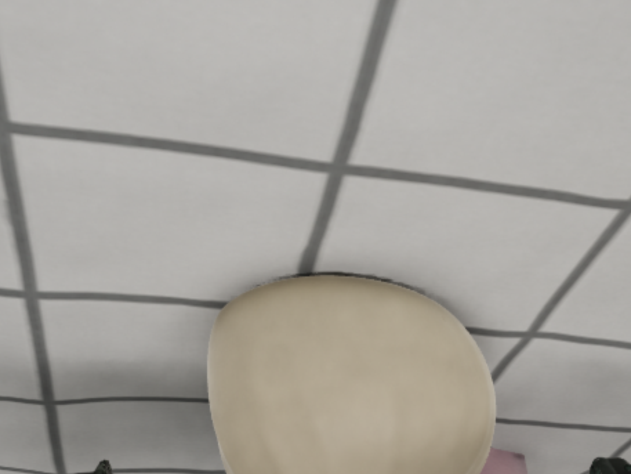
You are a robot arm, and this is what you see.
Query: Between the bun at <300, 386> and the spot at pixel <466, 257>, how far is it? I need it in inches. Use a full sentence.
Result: The vector from the spot at pixel <466, 257> to the bun at <300, 386> has a length of 1.4 inches.
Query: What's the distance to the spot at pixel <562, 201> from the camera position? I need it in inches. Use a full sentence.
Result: Measured from the camera, the spot at pixel <562, 201> is 4.3 inches away.
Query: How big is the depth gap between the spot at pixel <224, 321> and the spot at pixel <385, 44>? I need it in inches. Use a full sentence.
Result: Behind the spot at pixel <385, 44>, at a greater camera distance, sits the spot at pixel <224, 321>, by 1.6 inches.
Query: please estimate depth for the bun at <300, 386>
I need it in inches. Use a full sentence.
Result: The camera is separated from the bun at <300, 386> by 4.3 inches.
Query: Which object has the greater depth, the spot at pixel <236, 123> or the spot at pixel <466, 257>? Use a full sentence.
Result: Of the spot at pixel <236, 123> and the spot at pixel <466, 257>, the camera is farther from the spot at pixel <466, 257>.
